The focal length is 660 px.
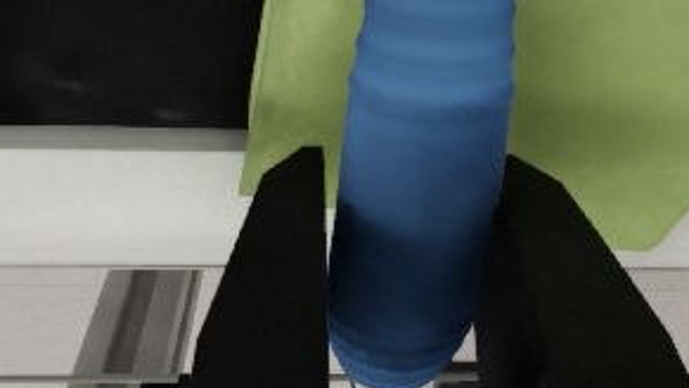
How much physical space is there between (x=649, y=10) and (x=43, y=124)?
0.124 metres

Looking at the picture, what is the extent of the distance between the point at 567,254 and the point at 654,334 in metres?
0.013

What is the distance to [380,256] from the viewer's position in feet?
0.289

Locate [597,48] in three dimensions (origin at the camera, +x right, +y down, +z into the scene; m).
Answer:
(0.046, -0.027, 0.118)

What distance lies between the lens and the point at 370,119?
7.6cm

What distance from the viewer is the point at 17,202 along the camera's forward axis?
165mm

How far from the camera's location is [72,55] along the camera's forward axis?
0.132 m

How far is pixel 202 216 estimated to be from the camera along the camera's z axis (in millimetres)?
169

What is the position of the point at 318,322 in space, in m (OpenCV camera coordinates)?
(-0.003, 0.013, 0.072)

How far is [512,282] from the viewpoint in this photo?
0.078 m

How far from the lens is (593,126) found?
0.425 feet

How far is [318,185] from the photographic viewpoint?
3.43 inches

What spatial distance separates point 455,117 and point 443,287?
28 millimetres

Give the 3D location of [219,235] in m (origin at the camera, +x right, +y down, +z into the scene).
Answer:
(-0.033, 0.010, 0.174)

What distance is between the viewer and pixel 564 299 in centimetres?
7.6
